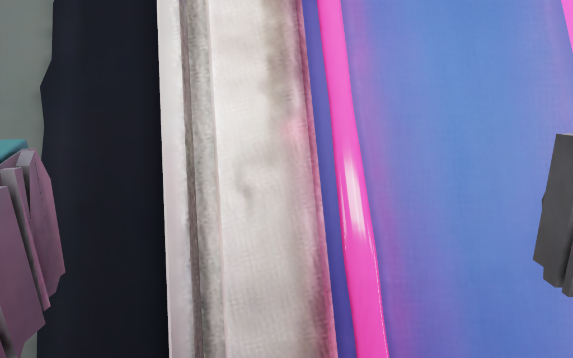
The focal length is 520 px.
In three-dimensional space, how far apart are point (511, 291) and point (264, 189)?

81mm

How far away does point (153, 181) sit from the point where this was shot?

173mm

Who's farther from the camera here, point (32, 151) or point (264, 189)?

point (264, 189)

What's the 3D distance point (365, 11) to point (153, 181)?

93mm

Between point (303, 318) and point (32, 151), how far is it?

83mm

Depth estimate for point (511, 291), please.

156mm

What's the distance from my viewpoint to point (365, 11)?

178mm

what is distance of point (188, 218) to the camera

142mm

